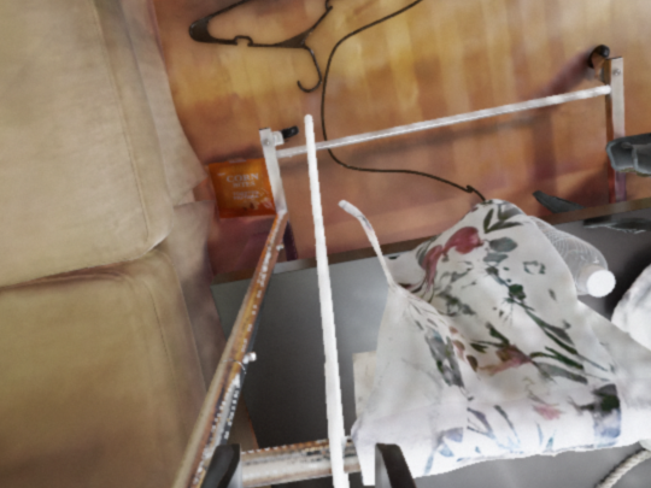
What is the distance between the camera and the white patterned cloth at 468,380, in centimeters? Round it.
33 centimeters.

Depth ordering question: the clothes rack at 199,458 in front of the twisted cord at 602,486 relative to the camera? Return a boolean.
True

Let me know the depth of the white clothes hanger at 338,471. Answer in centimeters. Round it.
28 centimeters.

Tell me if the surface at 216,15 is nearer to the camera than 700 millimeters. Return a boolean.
False

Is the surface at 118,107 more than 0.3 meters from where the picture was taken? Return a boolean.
True

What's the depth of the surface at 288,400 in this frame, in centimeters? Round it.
75 centimeters.

